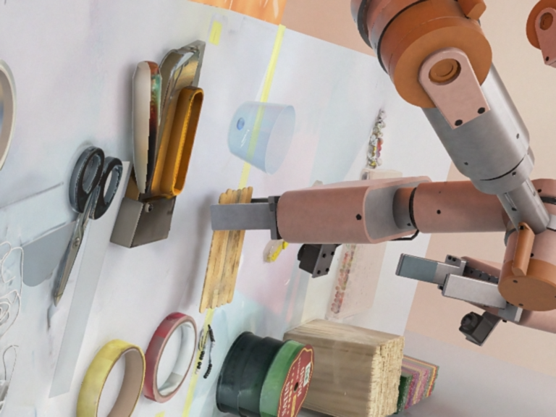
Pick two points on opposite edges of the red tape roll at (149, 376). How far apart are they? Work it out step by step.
True span ≈ 8.3 cm
Edges: (154, 400), (183, 313)
Span in pixels = √((183 - 154)² + (400 - 313)²) = 92 px
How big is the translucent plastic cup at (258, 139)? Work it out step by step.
True span ≈ 5.9 cm
Edges: (250, 164), (270, 102)
Span in pixels = √((270 - 250)² + (164 - 102)²) = 65 px
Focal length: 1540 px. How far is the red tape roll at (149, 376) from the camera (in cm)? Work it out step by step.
Depth = focal length × true span / span in pixels = 1540 × 8.3 / 92 = 138.9 cm
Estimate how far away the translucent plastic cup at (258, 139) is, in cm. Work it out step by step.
Depth = focal length × true span / span in pixels = 1540 × 5.9 / 65 = 139.8 cm
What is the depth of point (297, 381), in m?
1.580
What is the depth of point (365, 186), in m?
1.267
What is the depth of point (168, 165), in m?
1.267
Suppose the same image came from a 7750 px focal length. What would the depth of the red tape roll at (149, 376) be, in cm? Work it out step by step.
Depth = focal length × true span / span in pixels = 7750 × 8.3 / 92 = 699.2 cm
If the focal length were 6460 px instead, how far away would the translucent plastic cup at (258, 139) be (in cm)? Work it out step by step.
Depth = focal length × true span / span in pixels = 6460 × 5.9 / 65 = 586.4 cm
